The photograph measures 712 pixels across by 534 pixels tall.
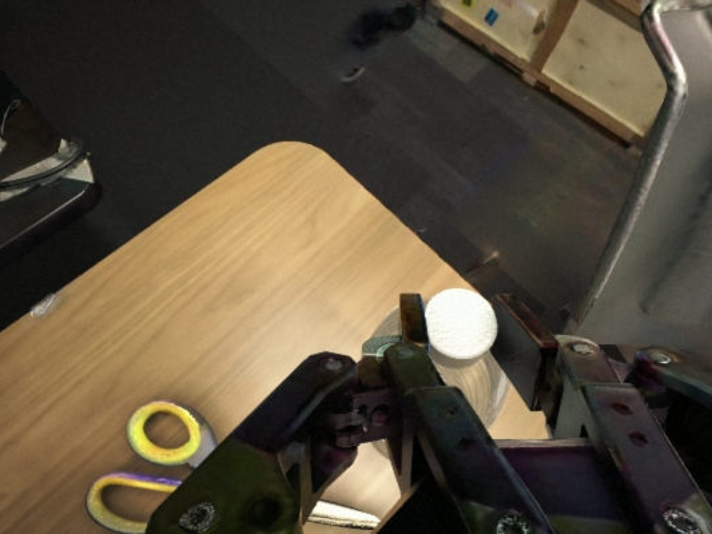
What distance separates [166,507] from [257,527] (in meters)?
0.016

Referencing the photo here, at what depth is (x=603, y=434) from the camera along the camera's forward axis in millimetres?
88

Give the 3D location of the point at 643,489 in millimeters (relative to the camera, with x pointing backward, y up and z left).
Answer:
(-74, -35, -45)

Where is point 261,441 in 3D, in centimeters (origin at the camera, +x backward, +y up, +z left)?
(-9.3, -3.3, 1.8)

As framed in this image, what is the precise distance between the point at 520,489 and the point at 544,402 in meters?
0.062

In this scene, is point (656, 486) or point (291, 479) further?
point (291, 479)

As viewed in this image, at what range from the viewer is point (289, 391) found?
0.108 m

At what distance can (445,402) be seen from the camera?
3.82 inches

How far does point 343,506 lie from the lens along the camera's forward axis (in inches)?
13.43

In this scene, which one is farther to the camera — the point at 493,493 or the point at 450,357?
the point at 450,357

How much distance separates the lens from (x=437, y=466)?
0.084m

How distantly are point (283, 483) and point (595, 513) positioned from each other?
0.169ft

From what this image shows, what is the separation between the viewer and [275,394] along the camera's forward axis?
0.107 meters

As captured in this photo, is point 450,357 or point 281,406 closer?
point 281,406

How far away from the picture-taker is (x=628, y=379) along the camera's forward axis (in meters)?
0.119

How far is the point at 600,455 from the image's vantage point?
8.8 cm
